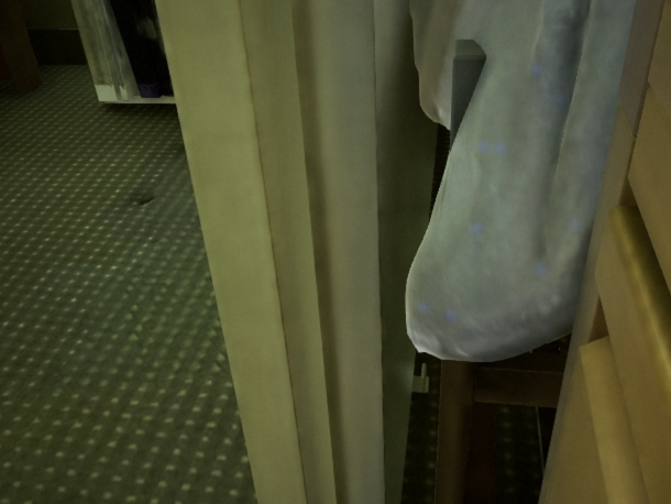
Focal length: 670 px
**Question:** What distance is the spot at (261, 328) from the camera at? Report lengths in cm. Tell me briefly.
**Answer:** Depth: 34.1 cm.

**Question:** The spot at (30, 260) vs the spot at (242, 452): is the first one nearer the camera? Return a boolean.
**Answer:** false

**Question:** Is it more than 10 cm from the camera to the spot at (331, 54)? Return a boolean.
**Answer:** true

